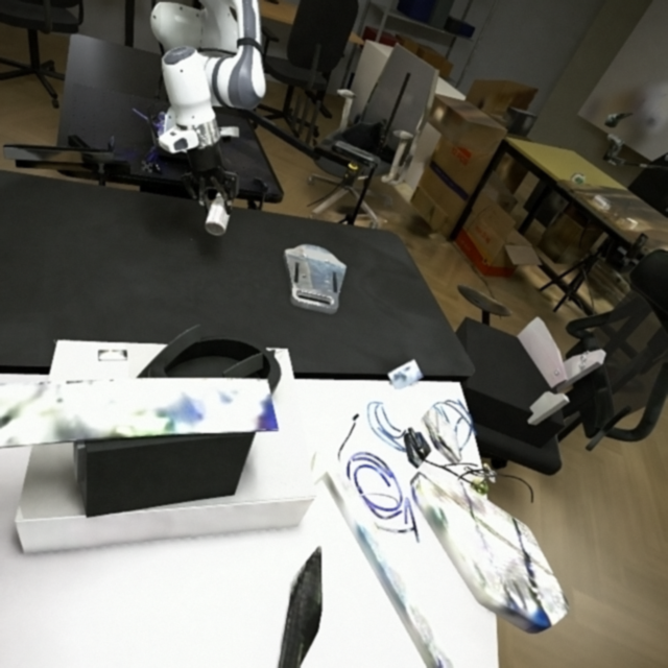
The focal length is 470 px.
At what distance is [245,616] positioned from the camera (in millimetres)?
701

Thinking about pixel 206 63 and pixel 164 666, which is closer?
pixel 164 666

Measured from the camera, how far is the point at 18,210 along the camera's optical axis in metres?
1.150

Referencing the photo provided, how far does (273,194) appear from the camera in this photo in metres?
1.616

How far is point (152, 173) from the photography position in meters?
1.450

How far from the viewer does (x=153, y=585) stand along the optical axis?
693 millimetres

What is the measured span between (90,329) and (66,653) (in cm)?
57.6

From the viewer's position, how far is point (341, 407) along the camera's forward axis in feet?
3.458

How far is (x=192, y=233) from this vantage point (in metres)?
1.309

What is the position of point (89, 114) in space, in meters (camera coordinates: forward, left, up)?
(1.591, 0.836, 0.750)

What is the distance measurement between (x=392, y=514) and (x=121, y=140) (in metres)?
1.428

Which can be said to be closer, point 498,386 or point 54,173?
point 498,386

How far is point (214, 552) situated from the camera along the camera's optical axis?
2.464ft

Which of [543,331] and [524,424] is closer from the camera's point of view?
[524,424]

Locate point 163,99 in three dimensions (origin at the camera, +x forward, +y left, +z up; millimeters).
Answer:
(1902, 697, 957)

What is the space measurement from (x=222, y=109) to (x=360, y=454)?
171.7cm

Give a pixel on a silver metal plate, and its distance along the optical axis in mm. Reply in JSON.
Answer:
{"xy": [307, 256], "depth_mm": 1373}

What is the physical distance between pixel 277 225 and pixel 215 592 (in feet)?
3.490

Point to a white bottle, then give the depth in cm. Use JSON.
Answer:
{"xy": [214, 220], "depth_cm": 113.4}
